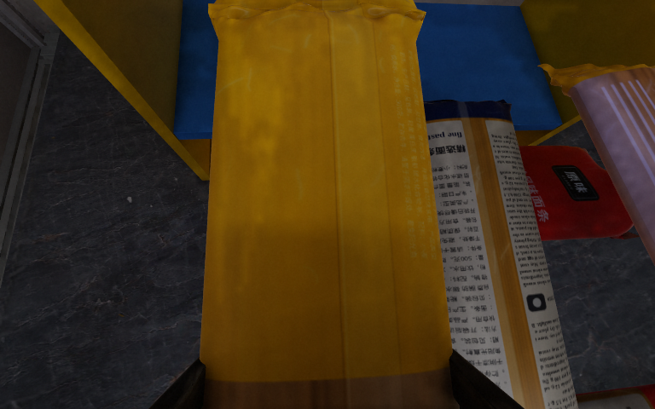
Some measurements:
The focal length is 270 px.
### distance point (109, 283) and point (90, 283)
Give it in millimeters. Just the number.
25

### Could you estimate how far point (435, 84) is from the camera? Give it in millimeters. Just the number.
363

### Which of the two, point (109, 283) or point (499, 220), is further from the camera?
point (109, 283)

